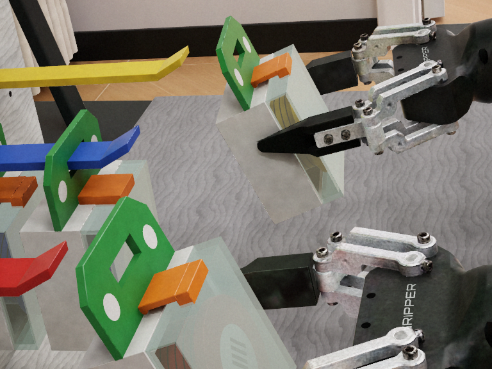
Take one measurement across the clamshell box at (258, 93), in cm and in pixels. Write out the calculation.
Physical span ≈ 12.2 cm
Edges: (223, 26), (319, 206)
Span in the image = √((319 − 223)² + (206 − 26)²) = 204 px
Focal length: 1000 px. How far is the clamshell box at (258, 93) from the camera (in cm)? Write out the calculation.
Distance from the camera = focal length × physical span ÷ span in the image = 1000 × 12.2 ÷ 204 = 59.8 cm
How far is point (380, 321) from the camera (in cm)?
38.7
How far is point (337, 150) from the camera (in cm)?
57.3
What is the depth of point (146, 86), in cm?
179.9
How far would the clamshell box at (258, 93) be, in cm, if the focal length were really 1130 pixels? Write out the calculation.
Distance from the camera = focal length × physical span ÷ span in the image = 1130 × 12.2 ÷ 204 = 67.6 cm
